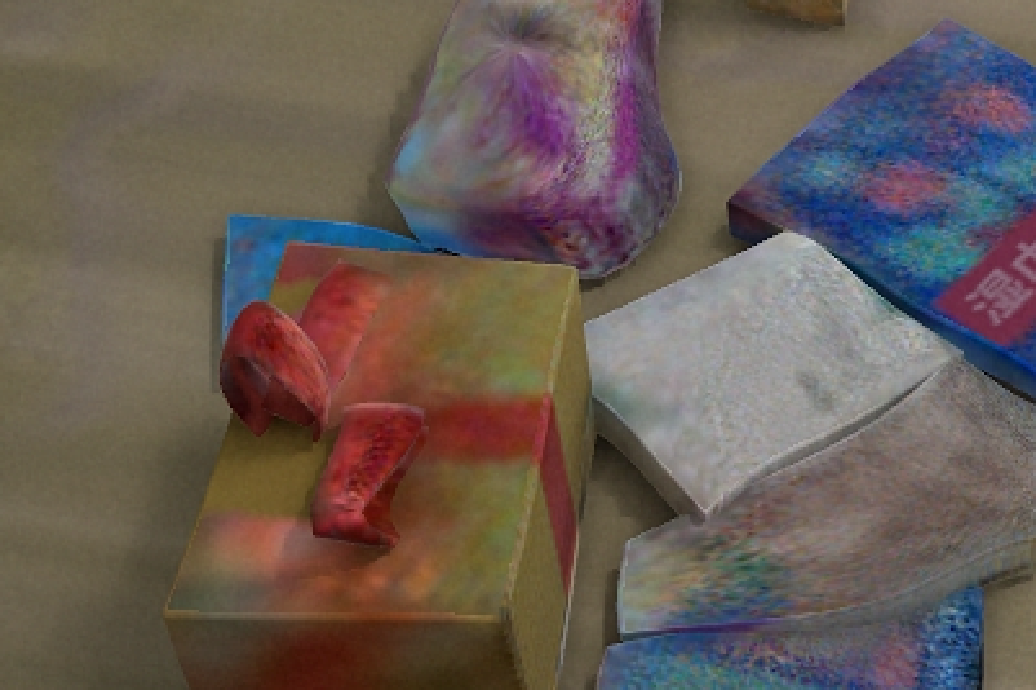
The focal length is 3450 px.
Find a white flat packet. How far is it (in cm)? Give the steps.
Location: (742, 373)
Edges: (612, 443), (870, 287)
Size in the image = sqrt((870 - 612)^2 + (443 - 287)^2) = 301 px
True size ≈ 15.3 cm
Distance = focal length * true size / size in the image = 3450 * 15.3 / 301 = 175.4 cm
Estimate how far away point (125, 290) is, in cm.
180.7
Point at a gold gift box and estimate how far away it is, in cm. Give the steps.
Location: (435, 512)
Edges: (206, 487), (578, 542)
Size in the image = sqrt((578 - 206)^2 + (542 - 487)^2) = 376 px
True size ≈ 18.3 cm
Distance = focal length * true size / size in the image = 3450 * 18.3 / 376 = 167.9 cm
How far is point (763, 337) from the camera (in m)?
1.72
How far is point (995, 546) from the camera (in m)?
1.63
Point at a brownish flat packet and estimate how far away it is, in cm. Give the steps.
Location: (835, 538)
Edges: (808, 456), (900, 617)
Size in the image = sqrt((900 - 808)^2 + (617 - 456)^2) = 185 px
True size ≈ 9.4 cm
Distance = focal length * true size / size in the image = 3450 * 9.4 / 185 = 175.3 cm
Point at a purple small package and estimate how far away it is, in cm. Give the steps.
Location: (512, 143)
Edges: (429, 73), (663, 117)
Size in the image = sqrt((663 - 429)^2 + (117 - 73)^2) = 238 px
True size ≈ 12.7 cm
Distance = focal length * true size / size in the image = 3450 * 12.7 / 238 = 184.1 cm
